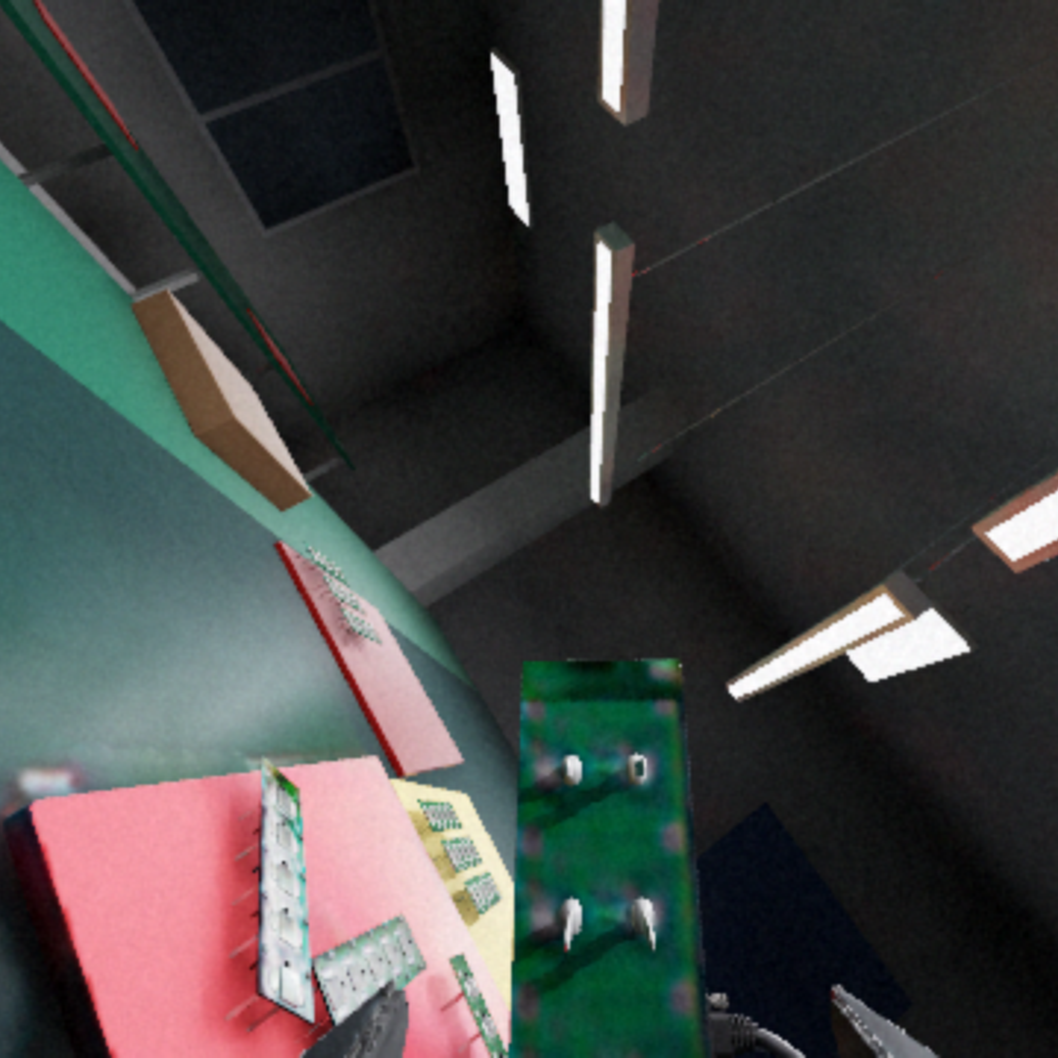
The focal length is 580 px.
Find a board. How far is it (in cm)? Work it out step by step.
Pixel: (286, 921)
Edge pixels: (268, 761), (268, 1019)
Span in pixels = 1019 - 761 = 258 px
True span ≈ 14.4 cm
Depth = focal length · true span / span in pixels = 580 · 14.4 / 258 = 32.4 cm
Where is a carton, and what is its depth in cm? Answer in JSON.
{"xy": [210, 374], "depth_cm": 85.6}
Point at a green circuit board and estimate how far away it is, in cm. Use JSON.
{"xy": [471, 985], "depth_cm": 47.8}
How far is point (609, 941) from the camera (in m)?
0.126
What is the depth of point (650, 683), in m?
0.148
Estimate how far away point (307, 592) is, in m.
0.849
